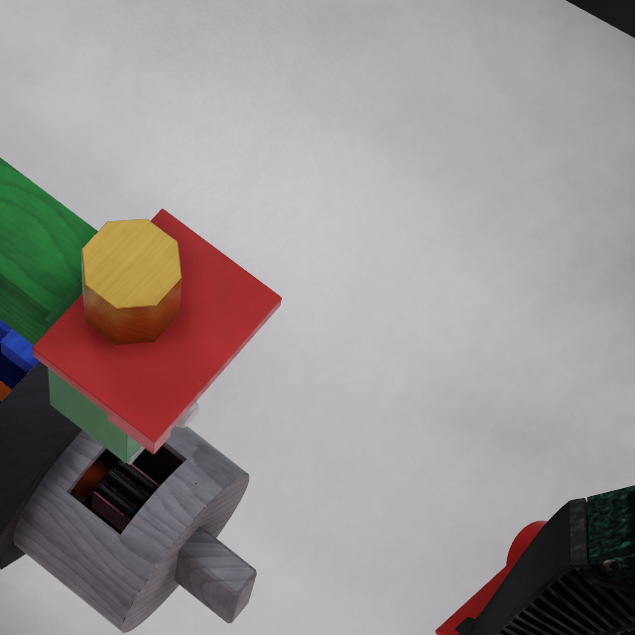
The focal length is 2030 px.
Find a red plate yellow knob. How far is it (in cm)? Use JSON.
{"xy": [139, 284], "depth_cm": 45.8}
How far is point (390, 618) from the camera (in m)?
0.72
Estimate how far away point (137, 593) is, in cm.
58.1
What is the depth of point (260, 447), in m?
0.74
